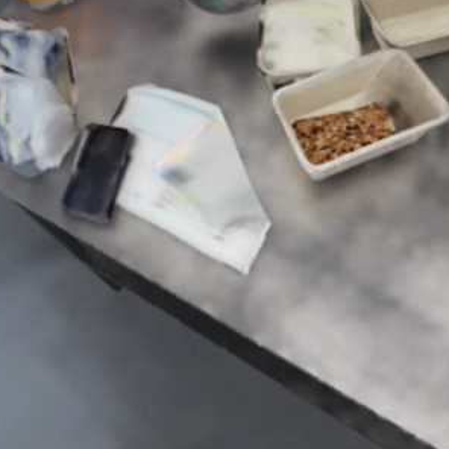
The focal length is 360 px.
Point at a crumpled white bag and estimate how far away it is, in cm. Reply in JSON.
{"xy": [21, 135], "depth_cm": 44.8}
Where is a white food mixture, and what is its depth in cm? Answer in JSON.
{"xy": [329, 38], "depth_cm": 46.5}
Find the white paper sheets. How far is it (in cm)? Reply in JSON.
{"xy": [196, 184], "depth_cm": 45.9}
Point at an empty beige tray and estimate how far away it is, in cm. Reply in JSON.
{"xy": [439, 29], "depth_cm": 52.1}
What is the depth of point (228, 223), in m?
0.426
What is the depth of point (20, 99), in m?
0.437
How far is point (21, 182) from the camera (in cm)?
50.6
